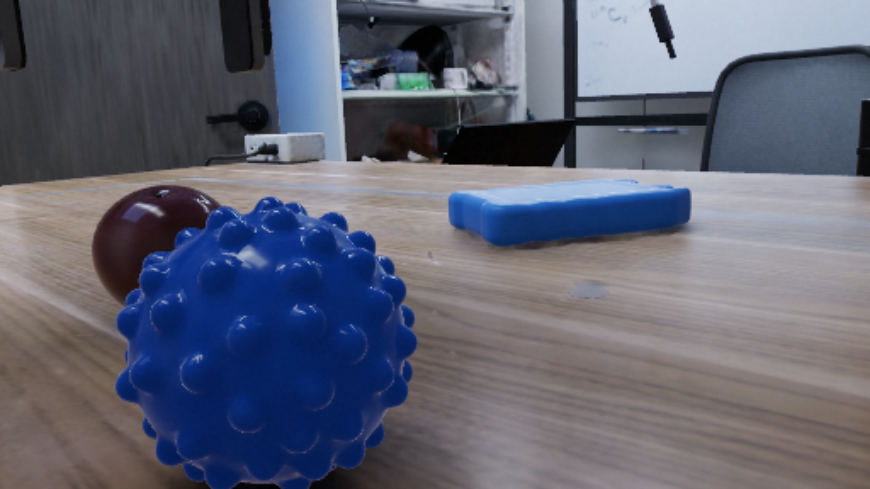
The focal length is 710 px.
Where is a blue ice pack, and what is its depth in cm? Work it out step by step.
Pixel: (503, 228)
Endpoints: (448, 221), (691, 201)
Size in the image = sqrt((691 - 448)^2 + (221 - 201)^2) = 244 px
Real size ≈ 14.7 cm
Depth = focal length * real size / size in the image = 710 * 14.7 / 244 = 42.8 cm
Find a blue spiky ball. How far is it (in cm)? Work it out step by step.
Pixel: (259, 381)
Endpoints: (127, 342), (417, 342)
Size in the image = 417 - 127 = 290 px
Real size ≈ 5.6 cm
Depth = focal length * real size / size in the image = 710 * 5.6 / 290 = 13.7 cm
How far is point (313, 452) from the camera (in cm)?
13.6
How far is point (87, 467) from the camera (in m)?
0.165
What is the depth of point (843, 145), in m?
1.741
